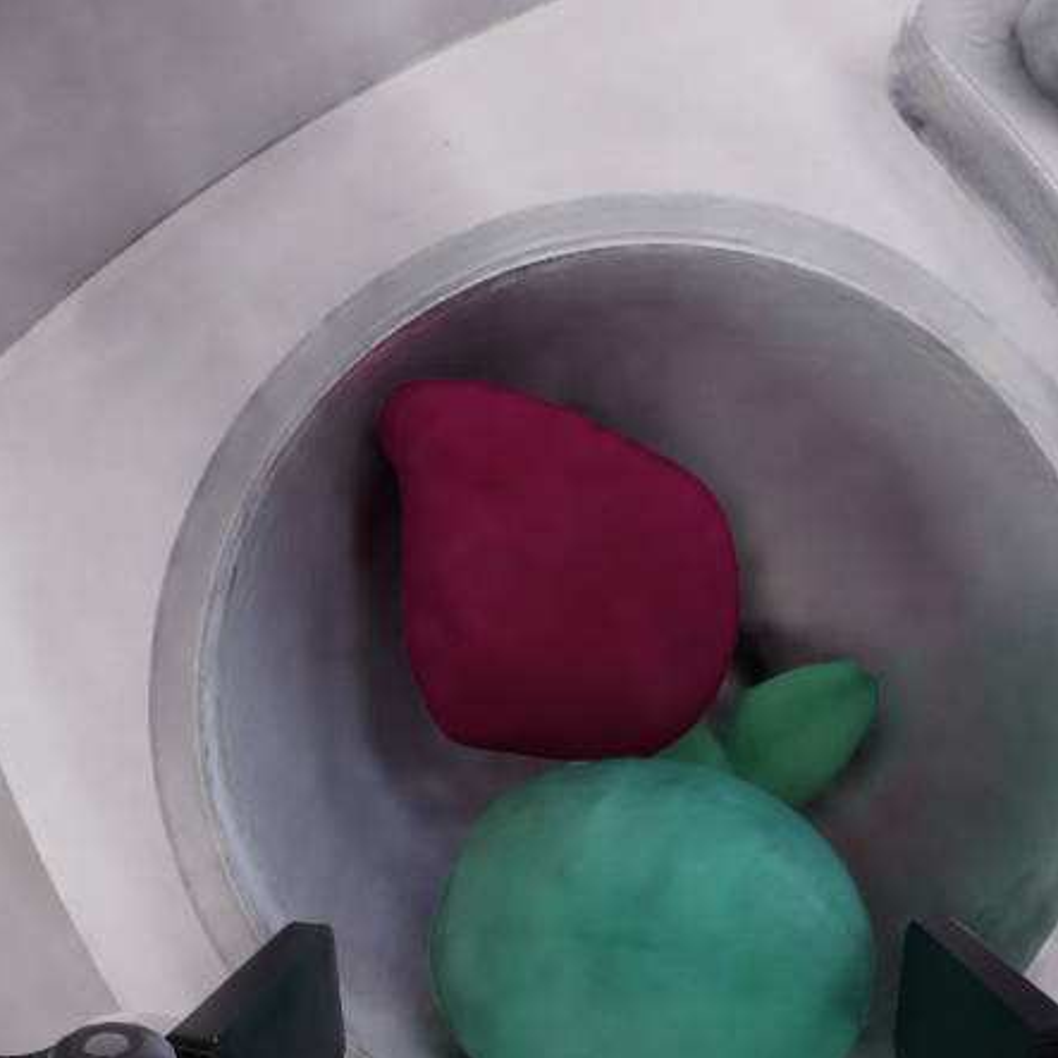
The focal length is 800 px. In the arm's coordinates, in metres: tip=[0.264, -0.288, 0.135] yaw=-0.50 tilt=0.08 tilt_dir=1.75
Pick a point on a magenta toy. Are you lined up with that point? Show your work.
Magenta toy: pixel (517, 519)
Going straight down, the gripper lands at: (627, 905)
Gap right in the picture ≈ -0.016 m
Gap up in the picture ≈ 0.067 m
Picture right, in the arm's axes = (cos(yaw), sin(yaw)) = (cos(-0.50), sin(-0.50)) = (0.878, -0.479)
Picture up, in the arm's axes = (-sin(yaw), cos(yaw)) = (0.479, 0.878)
Move = gap right × picture right + gap up × picture up = -0.016 × (0.878, -0.479) + 0.067 × (0.479, 0.878) = (0.018, 0.066) m
Goal = tip + move = (0.264, -0.288) + (0.018, 0.066) = (0.282, -0.222) m
Length of the move = √(0.018² + 0.066²) = 0.068 m
Lined up (within 0.02 m)? 0.068 ≥ 0.02, so no
